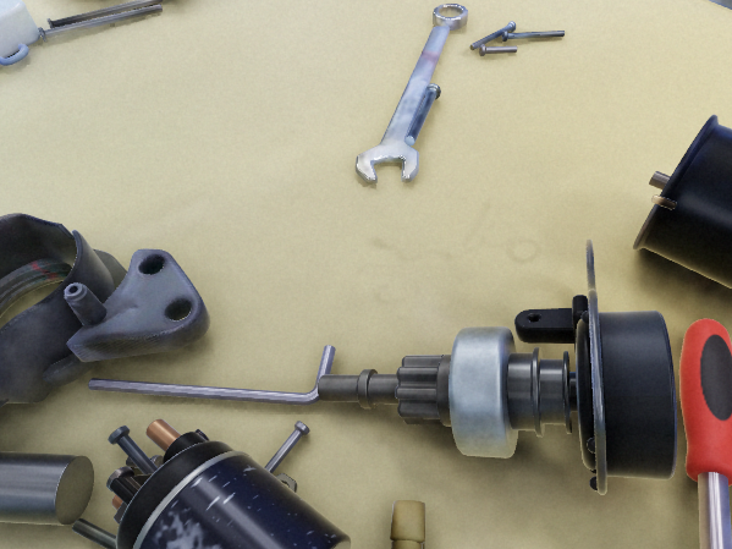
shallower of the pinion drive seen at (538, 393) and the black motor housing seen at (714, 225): The pinion drive.
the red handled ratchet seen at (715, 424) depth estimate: 19cm.
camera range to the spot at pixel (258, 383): 23cm.
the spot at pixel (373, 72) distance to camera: 39cm.
